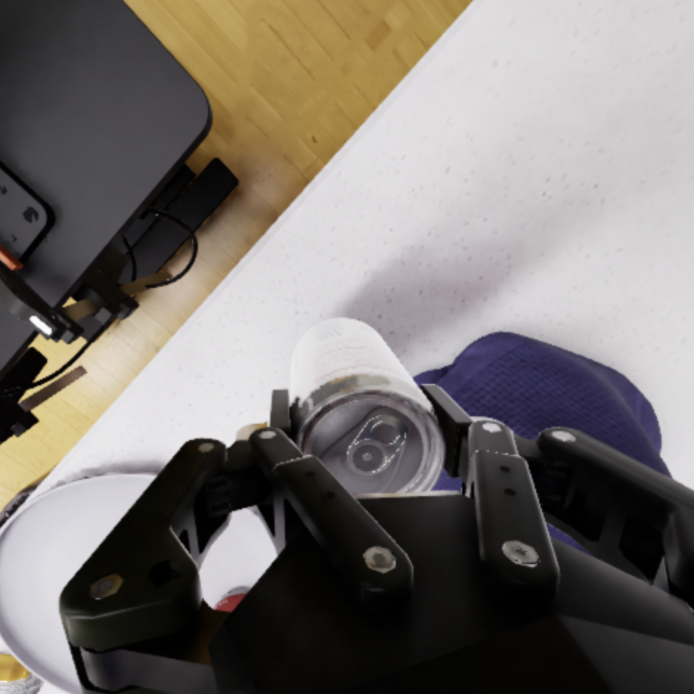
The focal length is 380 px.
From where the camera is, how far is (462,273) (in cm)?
27.1

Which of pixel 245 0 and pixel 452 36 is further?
pixel 245 0

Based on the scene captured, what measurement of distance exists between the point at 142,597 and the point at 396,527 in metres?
0.052

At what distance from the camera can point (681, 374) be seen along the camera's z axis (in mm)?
324

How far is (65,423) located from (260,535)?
1.159m

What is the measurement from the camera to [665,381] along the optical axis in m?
0.324

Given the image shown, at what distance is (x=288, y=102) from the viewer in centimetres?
96.9

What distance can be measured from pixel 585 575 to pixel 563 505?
4.9 cm

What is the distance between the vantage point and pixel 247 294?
24.7 centimetres

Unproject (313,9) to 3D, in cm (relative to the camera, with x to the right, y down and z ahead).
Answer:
(-10.3, -79.4, 92.8)

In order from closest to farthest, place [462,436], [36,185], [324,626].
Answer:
1. [324,626]
2. [462,436]
3. [36,185]

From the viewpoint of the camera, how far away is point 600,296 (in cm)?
29.4

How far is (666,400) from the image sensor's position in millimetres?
330

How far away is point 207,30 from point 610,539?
1196 mm

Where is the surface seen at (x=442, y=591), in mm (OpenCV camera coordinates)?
(15, 44, 70)

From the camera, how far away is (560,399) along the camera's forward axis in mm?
240

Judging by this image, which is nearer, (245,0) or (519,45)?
(519,45)

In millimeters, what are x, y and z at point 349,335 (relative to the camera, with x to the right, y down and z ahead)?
(-3, -4, 182)

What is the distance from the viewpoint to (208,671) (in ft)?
0.193

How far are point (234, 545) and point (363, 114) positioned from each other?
1045 millimetres

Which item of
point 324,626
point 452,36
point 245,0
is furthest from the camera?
point 245,0

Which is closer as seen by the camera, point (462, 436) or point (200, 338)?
point (462, 436)

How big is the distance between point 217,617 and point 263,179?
1083mm
